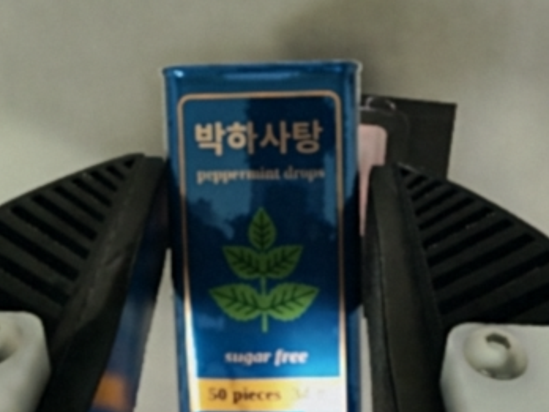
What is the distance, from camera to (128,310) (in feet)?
0.284

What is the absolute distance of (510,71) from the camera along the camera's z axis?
0.461 ft

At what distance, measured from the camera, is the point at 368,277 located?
11.0 cm

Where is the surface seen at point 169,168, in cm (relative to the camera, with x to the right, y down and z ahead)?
(-2.0, -0.8, 11.2)

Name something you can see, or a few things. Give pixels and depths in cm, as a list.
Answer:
- blue box (227, 206): 11.0 cm

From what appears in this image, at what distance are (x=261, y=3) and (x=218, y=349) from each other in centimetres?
8.4

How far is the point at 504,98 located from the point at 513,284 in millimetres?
72

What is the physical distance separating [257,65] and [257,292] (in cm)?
4.3

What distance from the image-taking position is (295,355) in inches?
4.48

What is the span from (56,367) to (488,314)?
2.29 inches

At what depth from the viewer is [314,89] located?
10.6 cm

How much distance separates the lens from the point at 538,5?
13.7 cm

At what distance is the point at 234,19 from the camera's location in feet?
0.470

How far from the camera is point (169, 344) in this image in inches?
6.42

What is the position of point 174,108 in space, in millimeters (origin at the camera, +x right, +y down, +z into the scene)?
(-19, -19, 109)
